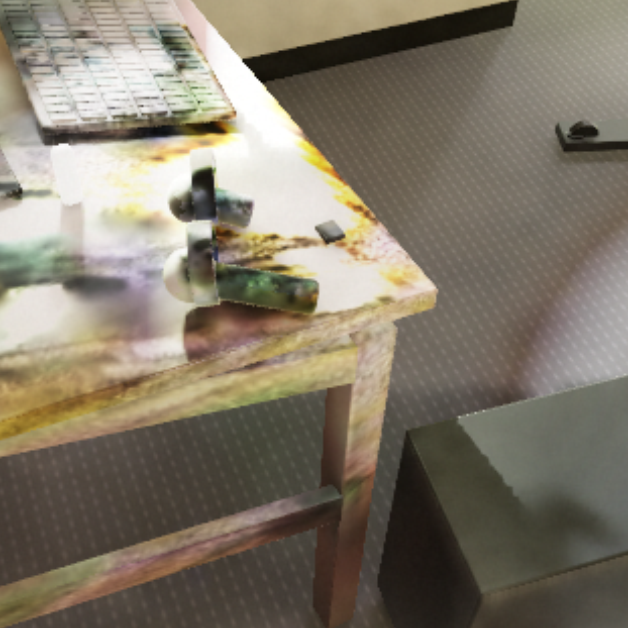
### what is distance of the keyboard located at (59, 59) to the camera
[inches] Answer in JSON.
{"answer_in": 47.0}

### Please report how much more distance separates the camera from the spot at (600, 208) than from the spot at (206, 255). [inches] Answer in JSON.
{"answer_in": 51.4}

### What distance is the spot at (257, 95) from the camera at? [inches] Answer in JSON.
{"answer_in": 46.9}

### checking depth order, the spot at (574, 196) or the spot at (122, 15) nearer the camera? Answer in JSON.
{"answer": "spot at (122, 15)"}

